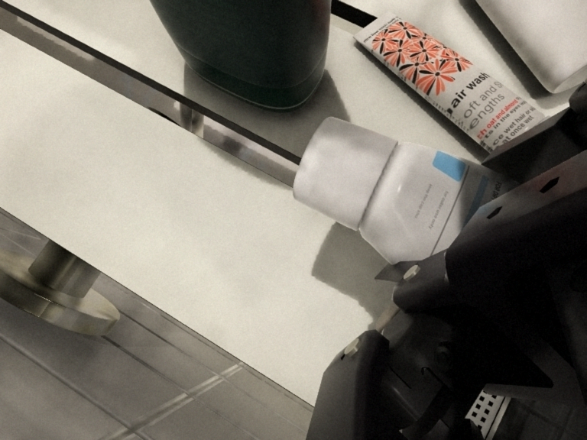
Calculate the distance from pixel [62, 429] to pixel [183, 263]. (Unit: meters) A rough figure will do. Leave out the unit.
0.08

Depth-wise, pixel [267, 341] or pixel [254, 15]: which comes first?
pixel [254, 15]

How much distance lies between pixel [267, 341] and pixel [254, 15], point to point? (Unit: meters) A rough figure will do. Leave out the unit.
0.13

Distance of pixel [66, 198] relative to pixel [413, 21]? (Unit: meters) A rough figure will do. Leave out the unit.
0.20

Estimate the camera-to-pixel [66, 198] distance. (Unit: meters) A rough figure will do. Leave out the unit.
0.21

